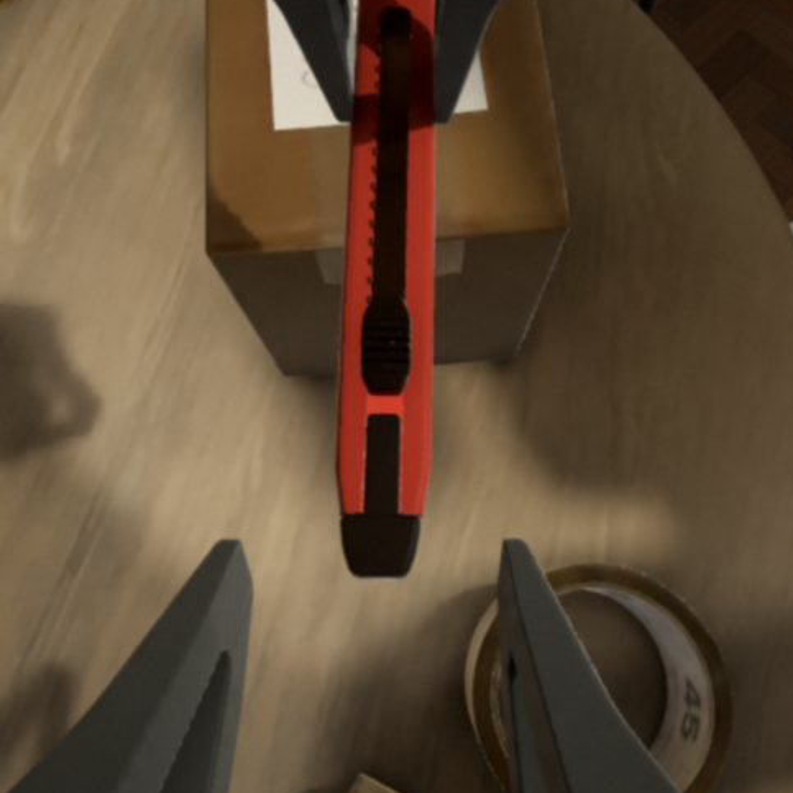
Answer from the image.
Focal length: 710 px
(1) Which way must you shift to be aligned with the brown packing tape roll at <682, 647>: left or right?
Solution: Right!
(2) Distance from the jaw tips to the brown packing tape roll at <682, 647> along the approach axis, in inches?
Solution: It's 2.7 inches.
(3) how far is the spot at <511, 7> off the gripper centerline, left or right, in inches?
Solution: Roughly 1.5 inches to the right.
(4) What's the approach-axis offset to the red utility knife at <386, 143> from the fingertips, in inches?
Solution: Close to 3.0 inches.
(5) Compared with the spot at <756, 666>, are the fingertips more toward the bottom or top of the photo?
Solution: The fingertips are nearer the top of the photo than the spot at <756, 666>.
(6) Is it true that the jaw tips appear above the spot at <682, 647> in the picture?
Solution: Yes.
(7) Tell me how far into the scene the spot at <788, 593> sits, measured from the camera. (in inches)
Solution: It's about 12.0 inches away.
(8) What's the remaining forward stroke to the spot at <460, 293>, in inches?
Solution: 5.7 inches ahead.
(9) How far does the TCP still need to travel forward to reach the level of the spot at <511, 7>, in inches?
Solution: Estimated 7.7 inches.
